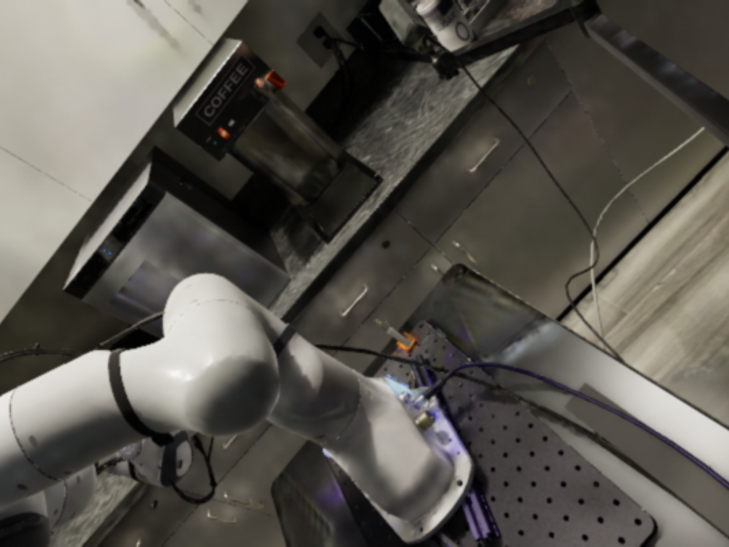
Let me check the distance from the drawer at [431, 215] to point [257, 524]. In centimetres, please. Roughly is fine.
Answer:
111
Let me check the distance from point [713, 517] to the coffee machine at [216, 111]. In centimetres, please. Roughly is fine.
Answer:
96
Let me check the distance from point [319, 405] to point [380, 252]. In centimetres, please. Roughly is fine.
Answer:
64
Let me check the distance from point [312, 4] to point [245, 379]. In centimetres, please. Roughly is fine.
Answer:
135
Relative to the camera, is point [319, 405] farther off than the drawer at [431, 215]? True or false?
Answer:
false
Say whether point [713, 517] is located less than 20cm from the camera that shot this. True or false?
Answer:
false
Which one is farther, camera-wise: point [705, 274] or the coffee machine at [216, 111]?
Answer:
point [705, 274]
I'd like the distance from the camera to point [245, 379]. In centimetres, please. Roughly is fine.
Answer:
41
